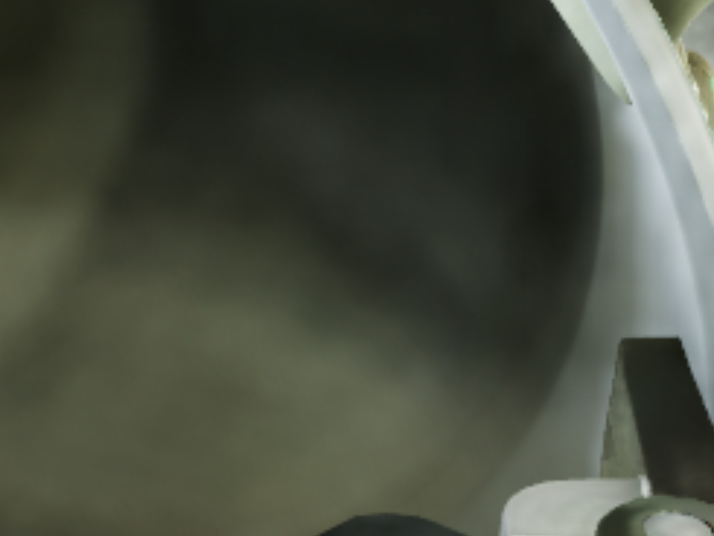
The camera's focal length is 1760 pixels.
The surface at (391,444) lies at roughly 0.263 m from the camera.
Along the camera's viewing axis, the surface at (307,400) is 0.262 m out.
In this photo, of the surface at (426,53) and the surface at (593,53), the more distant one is the surface at (426,53).
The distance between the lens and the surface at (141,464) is 0.269 m.
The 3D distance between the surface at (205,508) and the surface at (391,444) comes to 0.031 m.
